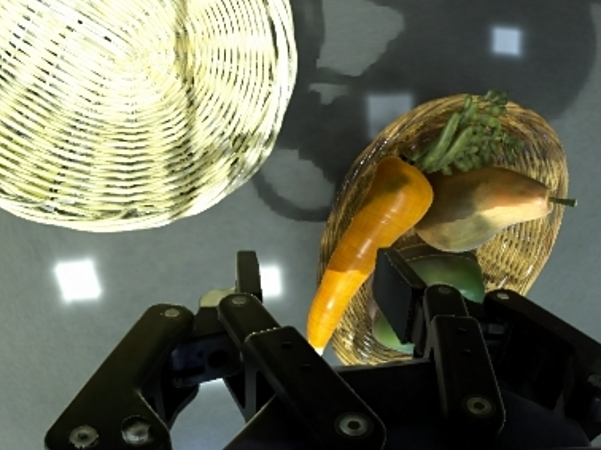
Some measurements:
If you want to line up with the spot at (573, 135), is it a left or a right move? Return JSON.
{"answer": "right"}
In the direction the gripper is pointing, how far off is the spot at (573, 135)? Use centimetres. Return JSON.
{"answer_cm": 13.9}
